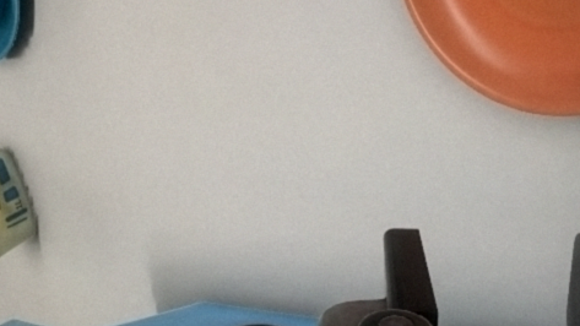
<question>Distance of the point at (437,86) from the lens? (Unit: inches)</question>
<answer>roughly 10.9 in</answer>
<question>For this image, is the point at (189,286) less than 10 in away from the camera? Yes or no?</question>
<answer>no</answer>
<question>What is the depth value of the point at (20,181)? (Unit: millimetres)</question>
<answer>roughly 499 mm</answer>
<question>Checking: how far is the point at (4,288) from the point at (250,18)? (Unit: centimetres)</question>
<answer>roughly 33.7 cm</answer>
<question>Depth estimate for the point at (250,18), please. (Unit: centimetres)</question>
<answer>roughly 32.7 cm</answer>
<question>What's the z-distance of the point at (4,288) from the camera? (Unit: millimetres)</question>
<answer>roughly 573 mm</answer>
